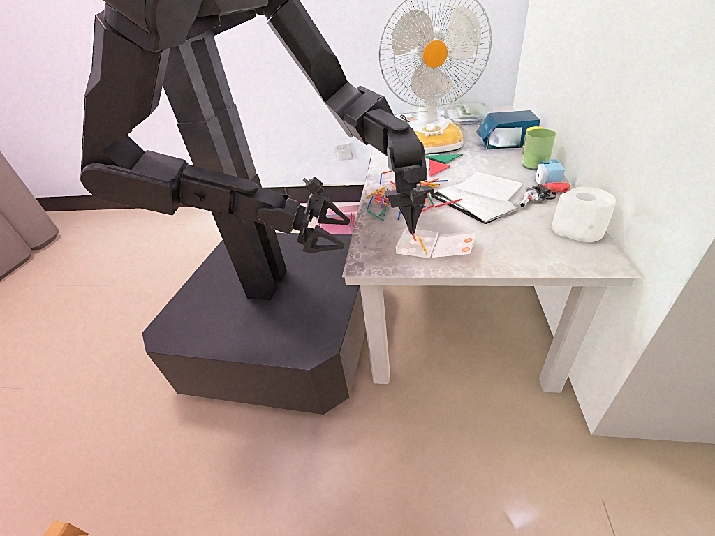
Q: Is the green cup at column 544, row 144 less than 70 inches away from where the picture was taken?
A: yes
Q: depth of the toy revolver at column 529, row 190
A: around 37.6 inches
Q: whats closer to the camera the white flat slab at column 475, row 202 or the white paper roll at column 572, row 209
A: the white paper roll
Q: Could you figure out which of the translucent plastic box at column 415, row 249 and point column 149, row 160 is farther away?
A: the translucent plastic box at column 415, row 249
